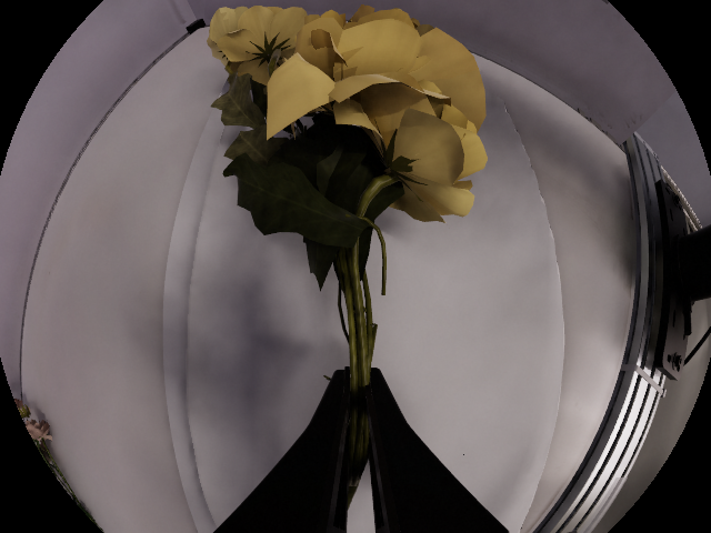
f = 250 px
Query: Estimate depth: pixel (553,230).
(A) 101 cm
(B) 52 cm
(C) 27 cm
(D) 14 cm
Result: D
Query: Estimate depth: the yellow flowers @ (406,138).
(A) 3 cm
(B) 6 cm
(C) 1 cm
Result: B
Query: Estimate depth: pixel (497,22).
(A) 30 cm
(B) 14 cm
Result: B
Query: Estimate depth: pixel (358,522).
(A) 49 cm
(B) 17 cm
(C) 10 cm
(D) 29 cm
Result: C
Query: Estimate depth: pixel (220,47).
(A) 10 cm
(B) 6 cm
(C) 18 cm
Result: A
